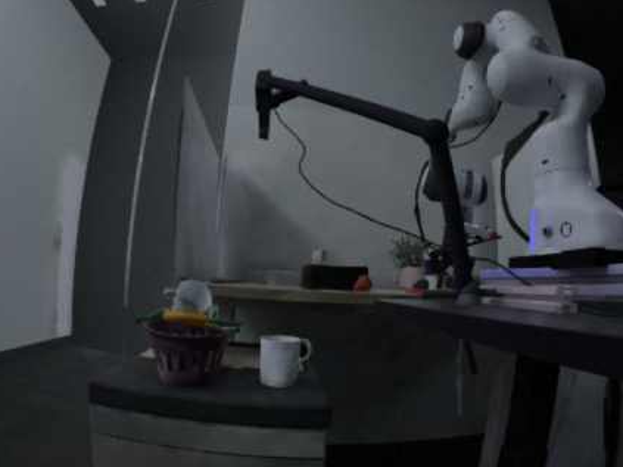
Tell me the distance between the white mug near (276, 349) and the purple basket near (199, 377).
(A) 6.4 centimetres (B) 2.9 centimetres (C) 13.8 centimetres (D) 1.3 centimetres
C
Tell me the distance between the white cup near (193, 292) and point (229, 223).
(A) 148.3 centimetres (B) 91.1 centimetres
B
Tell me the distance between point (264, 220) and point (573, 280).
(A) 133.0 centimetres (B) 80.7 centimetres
A
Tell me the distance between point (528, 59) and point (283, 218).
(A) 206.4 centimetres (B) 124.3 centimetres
B
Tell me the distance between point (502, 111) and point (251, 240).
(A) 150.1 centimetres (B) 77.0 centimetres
A
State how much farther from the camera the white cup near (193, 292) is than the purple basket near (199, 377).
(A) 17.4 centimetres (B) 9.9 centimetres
A
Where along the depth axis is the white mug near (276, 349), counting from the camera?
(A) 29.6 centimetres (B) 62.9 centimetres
B
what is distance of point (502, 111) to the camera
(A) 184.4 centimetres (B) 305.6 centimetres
A
